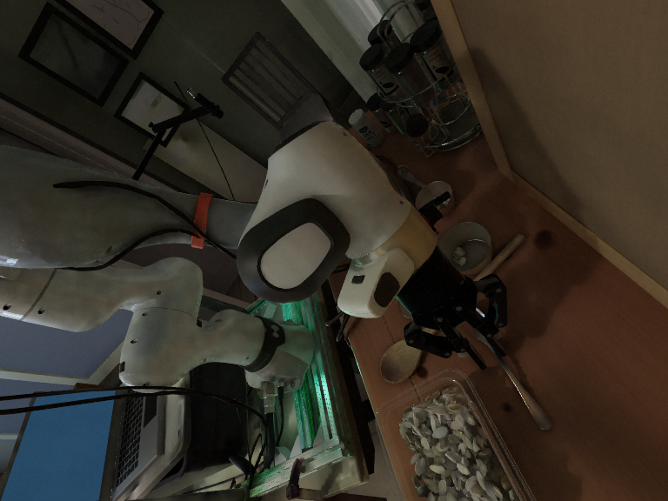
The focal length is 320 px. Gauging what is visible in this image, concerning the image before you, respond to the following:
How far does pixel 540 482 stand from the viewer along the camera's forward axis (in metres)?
0.35

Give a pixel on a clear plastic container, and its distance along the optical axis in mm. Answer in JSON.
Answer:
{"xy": [395, 457], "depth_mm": 401}

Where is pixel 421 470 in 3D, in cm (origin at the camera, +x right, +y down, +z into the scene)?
(10.8, 27.3, 39.1)

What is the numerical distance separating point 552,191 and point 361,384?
1371mm

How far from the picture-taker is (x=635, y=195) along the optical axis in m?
0.26

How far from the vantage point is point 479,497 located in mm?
341

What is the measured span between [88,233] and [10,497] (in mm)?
848

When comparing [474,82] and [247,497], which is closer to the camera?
[474,82]

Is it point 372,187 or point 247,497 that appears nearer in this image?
point 372,187

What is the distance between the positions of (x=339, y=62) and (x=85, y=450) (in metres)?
2.04

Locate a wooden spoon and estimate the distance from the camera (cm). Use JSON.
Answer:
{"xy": [401, 368], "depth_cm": 50.4}

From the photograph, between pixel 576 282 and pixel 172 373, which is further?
pixel 172 373

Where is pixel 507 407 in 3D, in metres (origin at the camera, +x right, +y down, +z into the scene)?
(0.218, 0.198, 0.398)

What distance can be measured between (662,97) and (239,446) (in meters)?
0.95

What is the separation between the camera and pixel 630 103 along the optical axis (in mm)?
203

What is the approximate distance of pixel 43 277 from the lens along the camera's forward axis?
434 mm

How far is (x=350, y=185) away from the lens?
0.28m

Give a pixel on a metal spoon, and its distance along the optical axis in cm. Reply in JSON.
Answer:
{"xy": [531, 406], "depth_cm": 38.0}

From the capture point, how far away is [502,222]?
503mm

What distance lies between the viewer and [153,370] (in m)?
0.51
